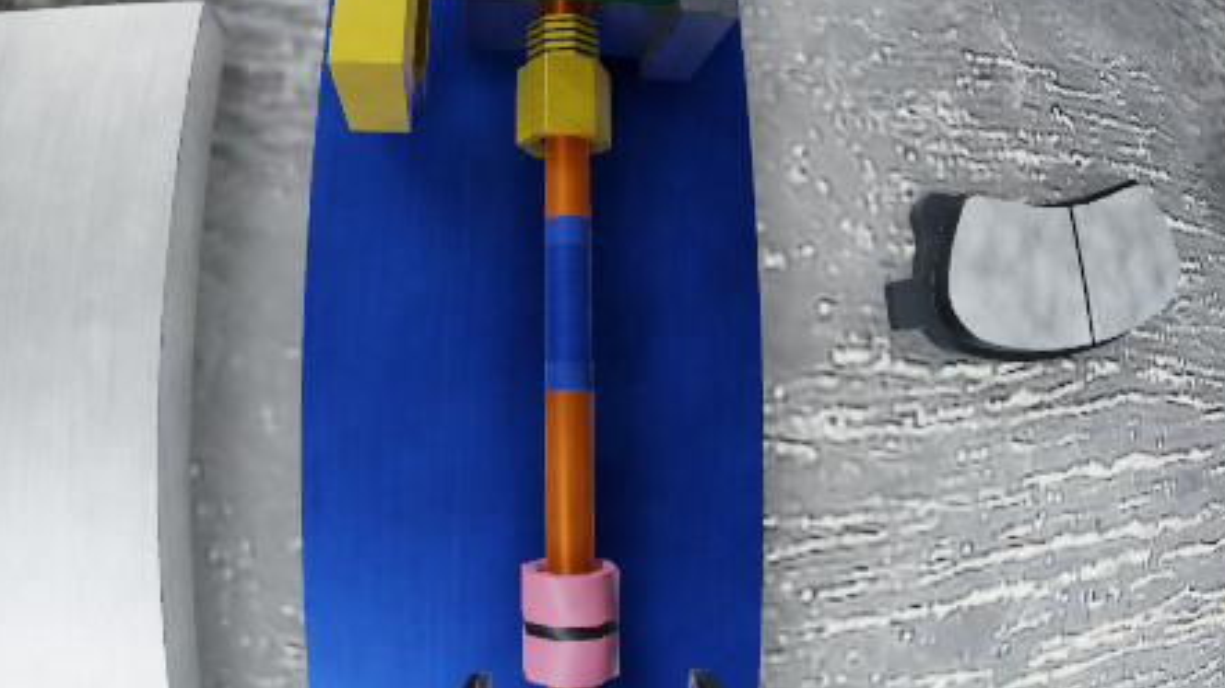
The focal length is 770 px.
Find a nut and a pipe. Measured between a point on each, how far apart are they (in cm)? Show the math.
Nut: at (571, 106), depth ≈ 13.3 cm
Pipe: at (576, 548), depth ≈ 12.2 cm
Offset in the image plane ≈ 7.5 cm
Depth offset = 13.3 - 12.2 = 1.1 cm
Distance = sqrt(offset in the image plane^2 + depth offset^2) = sqrt(7.5^2 + 1.1^2) = 7.6 cm
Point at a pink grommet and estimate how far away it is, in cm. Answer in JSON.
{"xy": [562, 628], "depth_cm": 11.5}
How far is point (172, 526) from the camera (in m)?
0.142
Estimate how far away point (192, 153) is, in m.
0.157
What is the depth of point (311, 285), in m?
0.147
